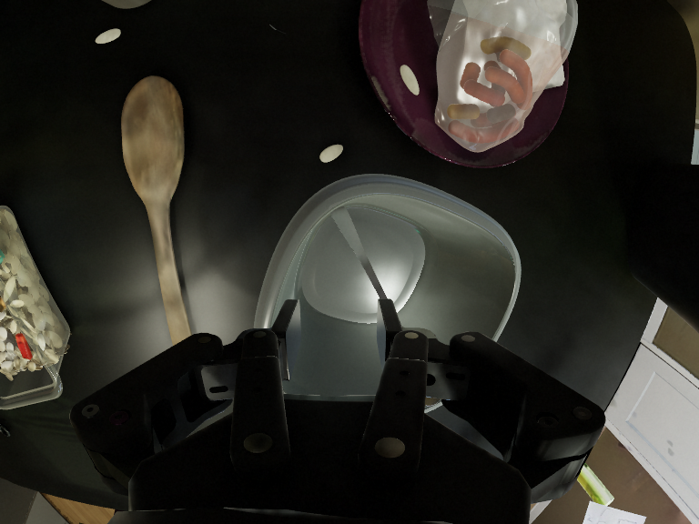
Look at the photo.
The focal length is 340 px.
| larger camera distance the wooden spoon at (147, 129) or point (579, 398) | wooden spoon at (147, 129) |
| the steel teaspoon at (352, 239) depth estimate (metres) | 0.245 |
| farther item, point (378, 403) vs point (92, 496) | point (92, 496) |
